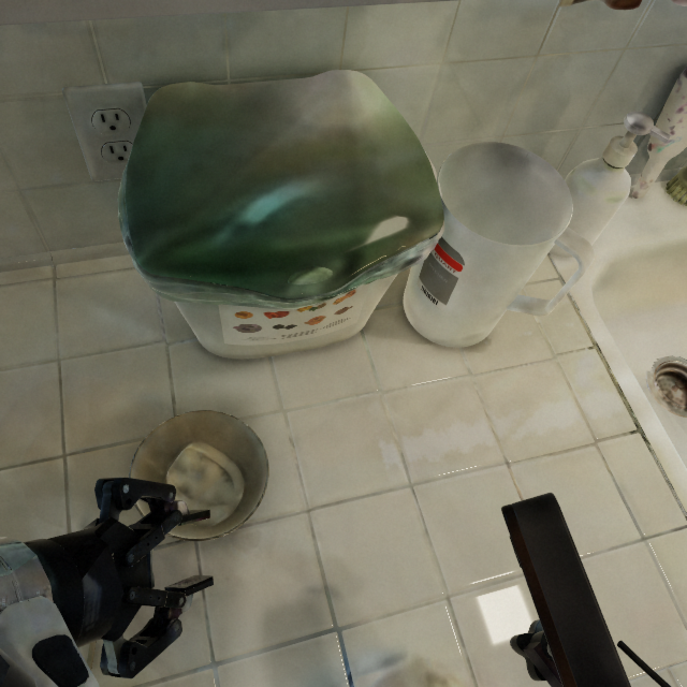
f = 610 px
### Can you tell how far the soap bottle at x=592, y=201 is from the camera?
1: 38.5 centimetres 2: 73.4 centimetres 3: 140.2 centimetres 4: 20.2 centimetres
2

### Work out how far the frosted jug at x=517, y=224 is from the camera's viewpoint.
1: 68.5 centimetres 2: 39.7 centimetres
1

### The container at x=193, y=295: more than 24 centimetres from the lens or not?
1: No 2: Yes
2

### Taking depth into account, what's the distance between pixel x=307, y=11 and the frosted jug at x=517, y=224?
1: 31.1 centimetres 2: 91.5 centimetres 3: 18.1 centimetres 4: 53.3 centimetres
1

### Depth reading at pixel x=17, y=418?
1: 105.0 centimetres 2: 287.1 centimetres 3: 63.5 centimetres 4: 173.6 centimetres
3

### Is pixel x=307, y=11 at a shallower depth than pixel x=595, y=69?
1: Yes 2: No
1

